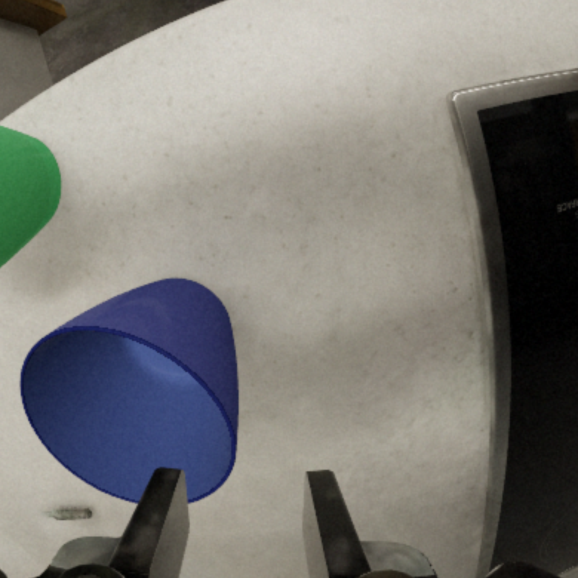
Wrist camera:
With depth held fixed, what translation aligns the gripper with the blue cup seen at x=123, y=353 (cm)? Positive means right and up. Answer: (-6.0, 1.3)
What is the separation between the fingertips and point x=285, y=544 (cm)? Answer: 22.0
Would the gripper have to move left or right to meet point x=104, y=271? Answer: left
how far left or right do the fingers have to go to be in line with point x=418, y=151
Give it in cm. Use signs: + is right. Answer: 7.3
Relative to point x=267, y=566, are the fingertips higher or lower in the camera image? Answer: higher
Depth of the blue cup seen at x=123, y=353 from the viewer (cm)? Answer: 18.0
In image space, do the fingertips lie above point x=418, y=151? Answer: no
